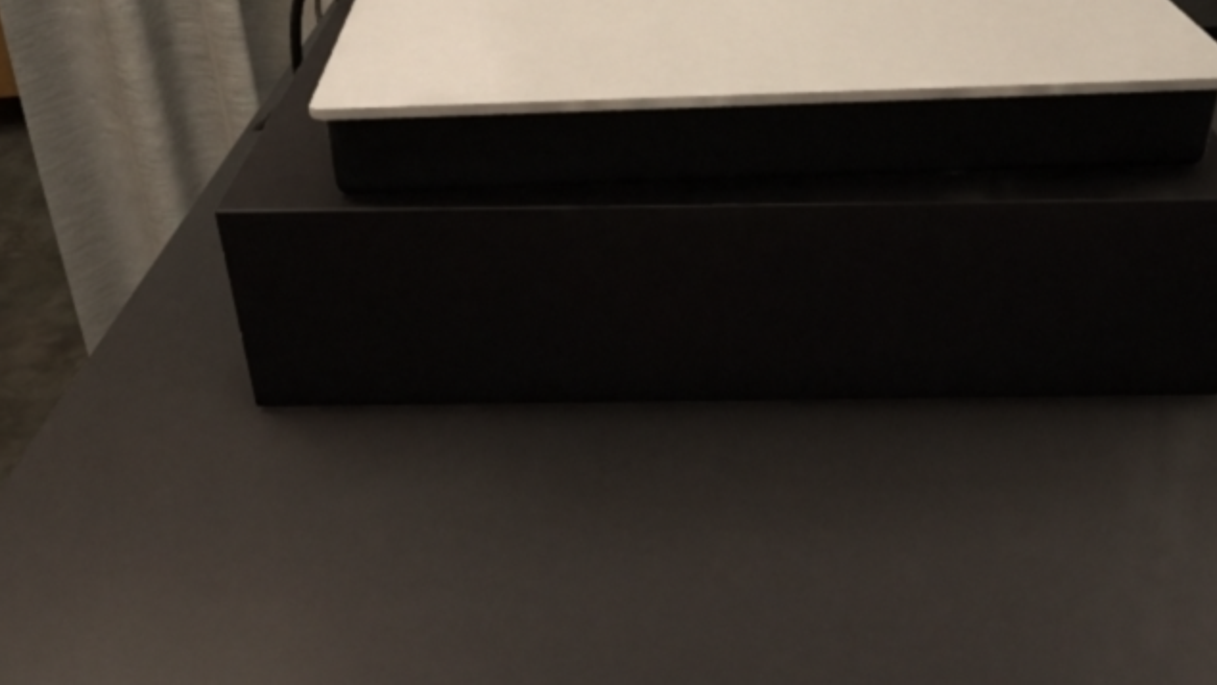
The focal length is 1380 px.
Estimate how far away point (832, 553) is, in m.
0.495
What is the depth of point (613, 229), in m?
0.529
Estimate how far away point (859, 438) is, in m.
0.552
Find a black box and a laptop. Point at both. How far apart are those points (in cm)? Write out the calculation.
Black box: pixel (786, 309), depth ~ 54.9 cm
Laptop: pixel (1029, 85), depth ~ 49.6 cm
Gap across the image ~ 11.5 cm
Depth gap = 54.9 - 49.6 = 5.3 cm
Total distance = sqrt(gap across the image**2 + depth gap**2) = sqrt(11.5**2 + 5.3**2) = 12.7 cm
